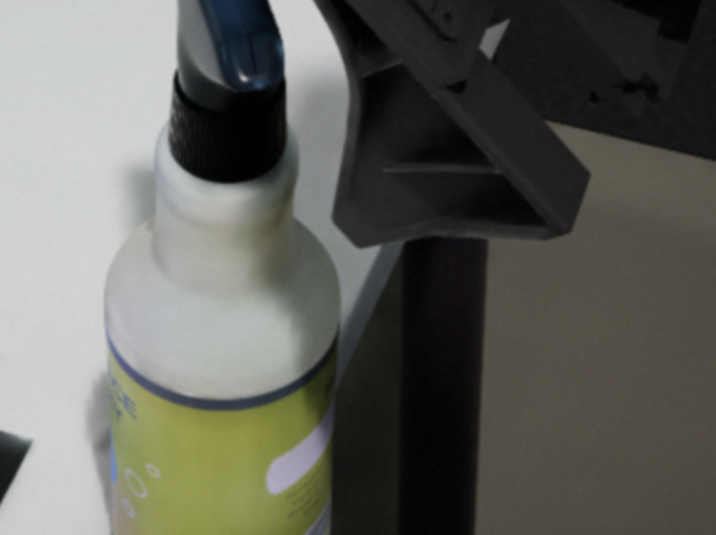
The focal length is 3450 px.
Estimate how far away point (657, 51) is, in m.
0.845
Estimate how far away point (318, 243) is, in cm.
102.5
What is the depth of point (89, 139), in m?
1.231
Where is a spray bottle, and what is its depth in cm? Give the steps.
Location: (222, 303)
Edges: (105, 327), (339, 327)
Size in the image = 339 − 105 = 234 px
Actual size ≈ 6.9 cm
Distance = focal length × actual size ÷ size in the image = 3450 × 6.9 ÷ 234 = 101.7 cm
